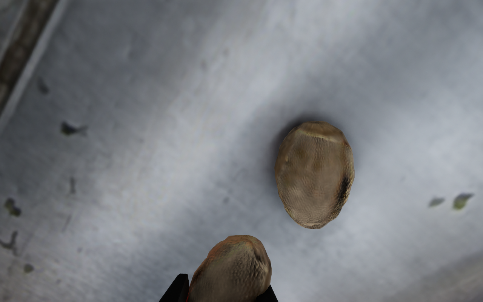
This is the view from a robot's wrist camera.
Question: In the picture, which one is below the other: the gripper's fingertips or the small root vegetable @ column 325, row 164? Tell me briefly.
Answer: In the picture, the gripper's fingertips are below the small root vegetable @ column 325, row 164.

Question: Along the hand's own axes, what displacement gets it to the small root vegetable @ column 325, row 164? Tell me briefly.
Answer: 4.3 centimeters right, 2.7 centimeters up and 3.8 centimeters forward.

